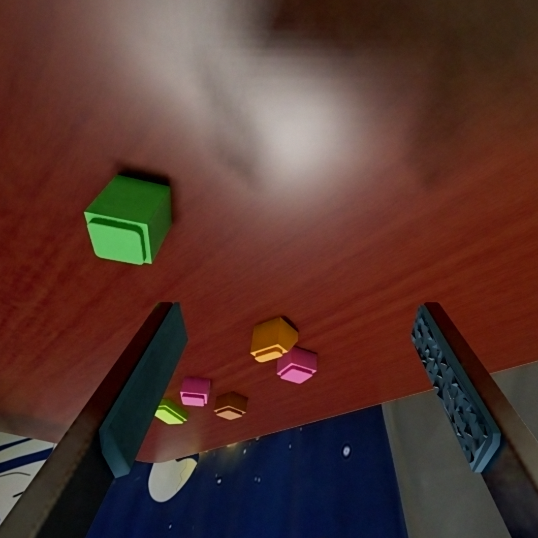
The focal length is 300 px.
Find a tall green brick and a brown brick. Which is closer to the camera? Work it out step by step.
Tall green brick: pixel (128, 206), depth ≈ 16.9 cm
Brown brick: pixel (232, 402), depth ≈ 40.7 cm
Compare the depths: 16.9 < 40.7
Closer: tall green brick
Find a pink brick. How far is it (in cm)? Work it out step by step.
Position in the image: (299, 372)
Edges: (277, 359), (316, 370)
Size in pixels = √((316 - 277)² + (370 - 359)²) = 41 px
Real size ≈ 4.5 cm
Depth = focal length × real size / size in pixels = 300 × 4.5 / 41 = 32.9 cm
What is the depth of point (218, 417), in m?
0.490
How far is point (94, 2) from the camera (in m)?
0.128
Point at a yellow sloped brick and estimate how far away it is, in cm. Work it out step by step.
Position in the image: (274, 335)
Edges: (251, 347), (296, 331)
Size in pixels = √((296 - 251)² + (347 - 331)²) = 48 px
Real size ≈ 4.7 cm
Depth = focal length × real size / size in pixels = 300 × 4.7 / 48 = 29.4 cm
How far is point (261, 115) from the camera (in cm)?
15.9
